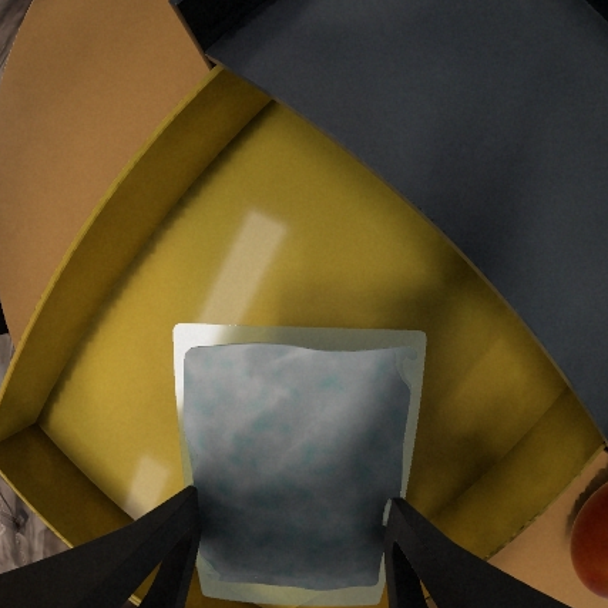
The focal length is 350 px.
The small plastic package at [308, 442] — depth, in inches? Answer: Looks like 3.3 inches.
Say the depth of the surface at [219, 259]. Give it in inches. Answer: Its depth is about 5.5 inches.
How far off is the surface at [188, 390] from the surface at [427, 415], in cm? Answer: I'd say 10.2 centimetres.
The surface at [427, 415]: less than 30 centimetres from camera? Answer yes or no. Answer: Yes
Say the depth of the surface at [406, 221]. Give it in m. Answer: It's 0.135 metres away.
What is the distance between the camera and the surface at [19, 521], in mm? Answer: It's roughly 1035 millimetres from the lens.
